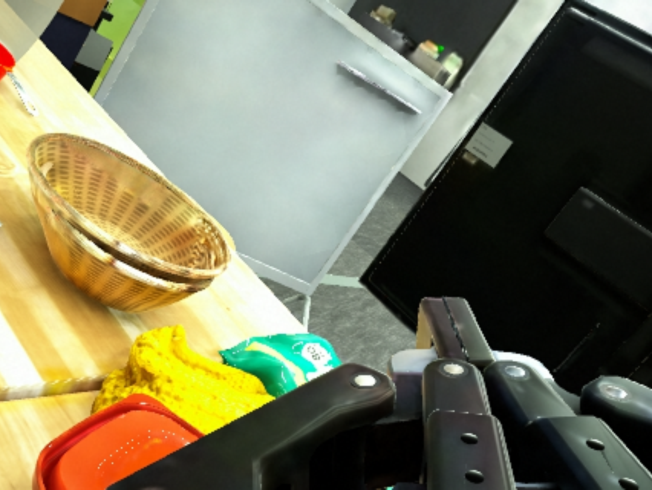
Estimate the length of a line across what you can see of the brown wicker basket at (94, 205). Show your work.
Real size ≈ 20.8 cm
Opposite edges: (26, 159), (231, 261)
Size in the image = sqrt((231 - 26)^2 + (261 - 159)^2) = 229 px
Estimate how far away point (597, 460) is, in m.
0.092
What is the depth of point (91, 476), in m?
0.306
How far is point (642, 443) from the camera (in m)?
0.124
